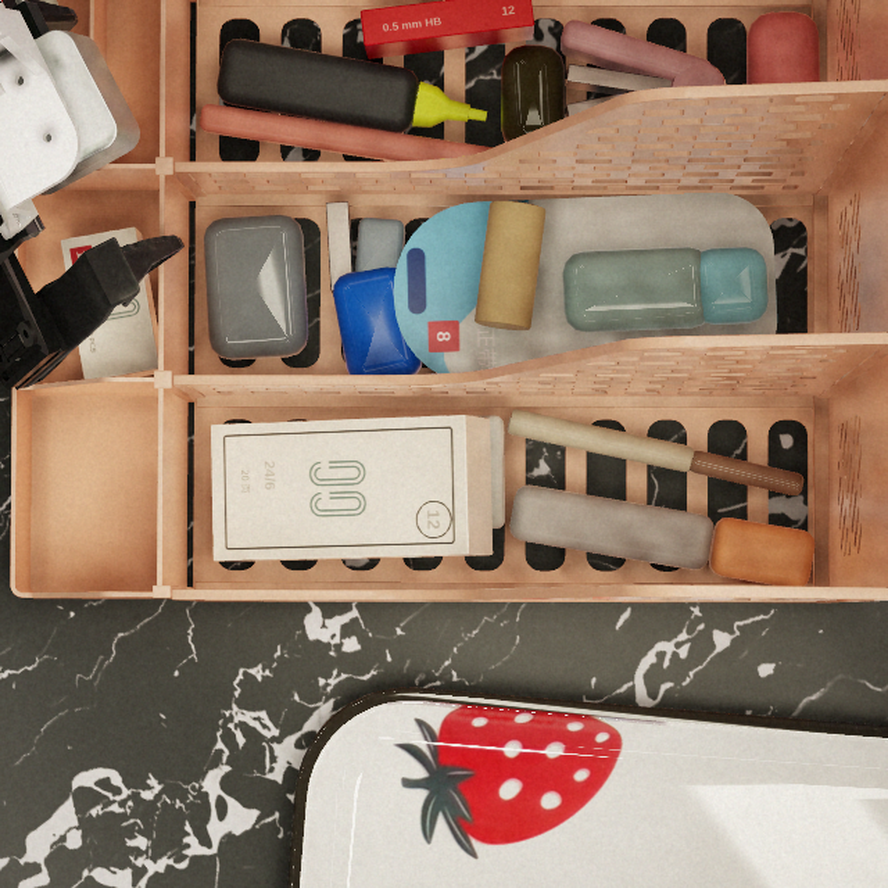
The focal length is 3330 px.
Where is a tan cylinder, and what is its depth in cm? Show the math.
Location: (507, 279)
Opposite edges: (502, 328), (518, 202)
Size in the image = √((518 - 502)² + (328 - 202)²) = 127 px
Real size ≈ 4.9 cm
Distance from the camera = focal length × real size / size in the image = 3330 × 4.9 / 127 = 128.5 cm
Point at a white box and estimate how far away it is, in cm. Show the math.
Location: (360, 489)
Opposite edges: (212, 491), (491, 484)
Size in the image = √((491 - 212)² + (491 - 484)²) = 279 px
Real size ≈ 10.9 cm
Distance from the camera = focal length × real size / size in the image = 3330 × 10.9 / 279 = 130.1 cm
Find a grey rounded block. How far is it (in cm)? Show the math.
Location: (240, 283)
Opposite edges: (252, 215), (259, 357)
Size in the image = √((259 - 252)² + (357 - 215)²) = 142 px
Real size ≈ 5.6 cm
Distance from the camera = focal length × real size / size in the image = 3330 × 5.6 / 142 = 131.3 cm
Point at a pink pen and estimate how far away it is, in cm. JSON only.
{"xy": [222, 117], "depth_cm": 131.4}
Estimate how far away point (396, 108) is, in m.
1.309
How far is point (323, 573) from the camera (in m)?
1.318
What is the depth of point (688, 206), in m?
1.299
